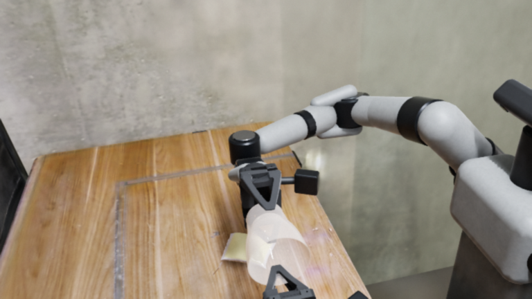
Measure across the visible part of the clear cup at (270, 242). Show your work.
Physical span ≈ 8.5 cm
Endpoints: (245, 246), (303, 239)
Span in pixels = √((303 - 245)² + (246 - 239)²) = 58 px
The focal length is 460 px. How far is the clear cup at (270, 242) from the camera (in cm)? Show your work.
Depth = focal length · physical span / span in pixels = 460 · 8.5 / 58 = 67.4 cm
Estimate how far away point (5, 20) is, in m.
1.19
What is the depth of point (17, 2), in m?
1.18
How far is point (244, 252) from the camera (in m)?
0.97
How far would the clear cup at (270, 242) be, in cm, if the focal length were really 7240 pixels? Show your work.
Depth = focal length · physical span / span in pixels = 7240 · 8.5 / 58 = 1061.0 cm
